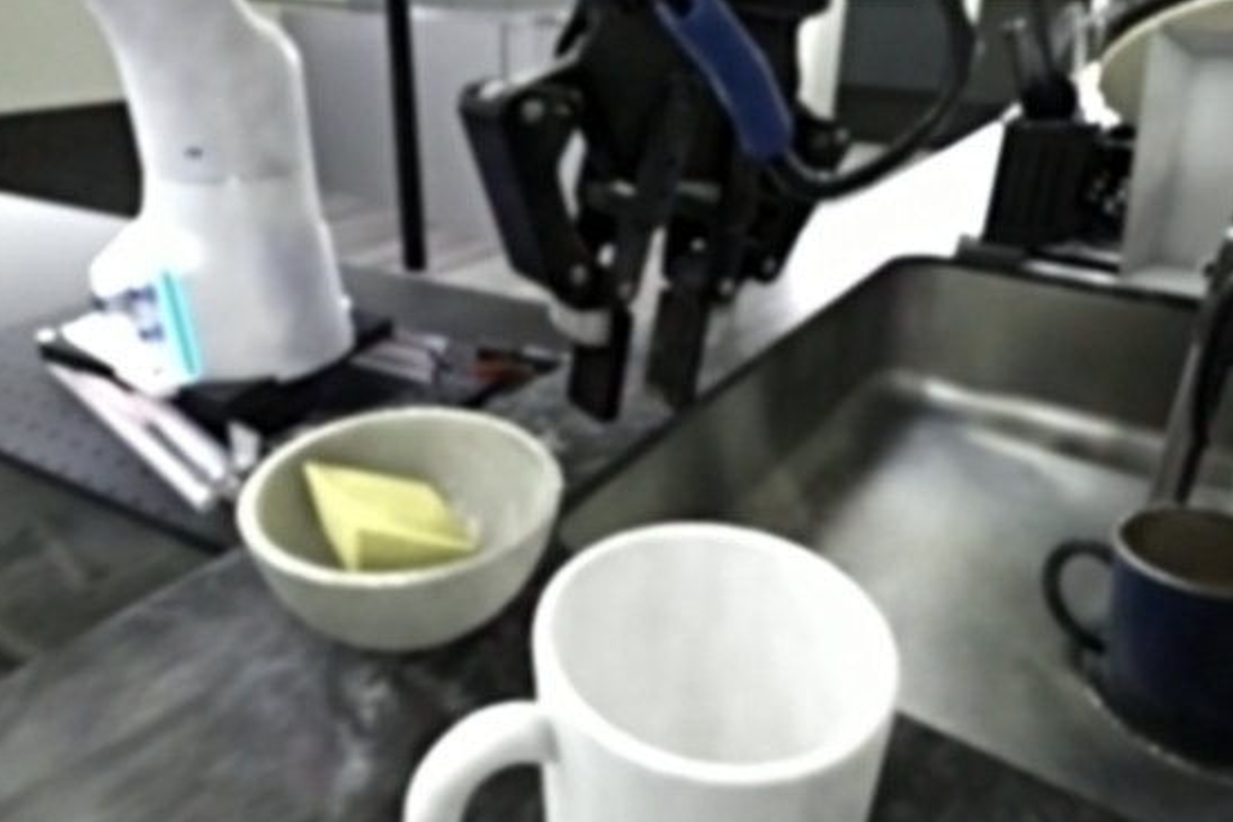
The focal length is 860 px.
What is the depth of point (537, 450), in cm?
33.8
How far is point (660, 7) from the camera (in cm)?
14.6
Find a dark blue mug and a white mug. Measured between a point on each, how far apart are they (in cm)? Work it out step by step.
Dark blue mug: at (1198, 657), depth ≈ 43.6 cm
White mug: at (664, 702), depth ≈ 24.9 cm
Offset across the image ≈ 29.5 cm
Depth offset = 43.6 - 24.9 = 18.7 cm
Straight-line distance = √(offset across the image² + depth offset²) = √(29.5² + 18.7²) = 34.9 cm
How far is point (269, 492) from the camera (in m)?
0.321
